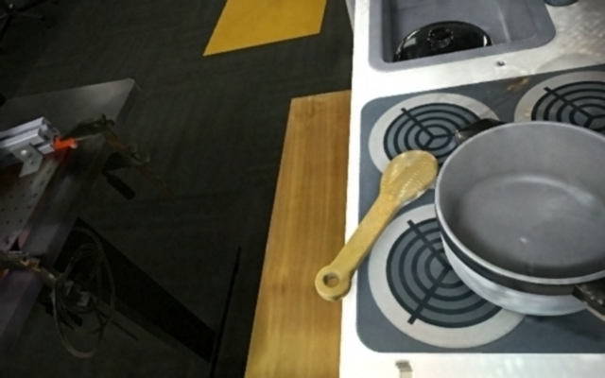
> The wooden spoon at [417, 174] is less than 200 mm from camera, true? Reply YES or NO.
NO
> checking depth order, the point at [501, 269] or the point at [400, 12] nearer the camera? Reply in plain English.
I'd say the point at [501, 269].
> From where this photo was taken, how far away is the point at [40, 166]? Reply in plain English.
It's roughly 748 mm from the lens.
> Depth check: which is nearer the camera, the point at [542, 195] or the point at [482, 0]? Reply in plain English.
Pretty sure it's the point at [542, 195].
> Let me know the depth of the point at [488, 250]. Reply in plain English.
It's about 329 mm away.
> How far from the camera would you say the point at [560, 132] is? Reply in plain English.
About 312 mm.
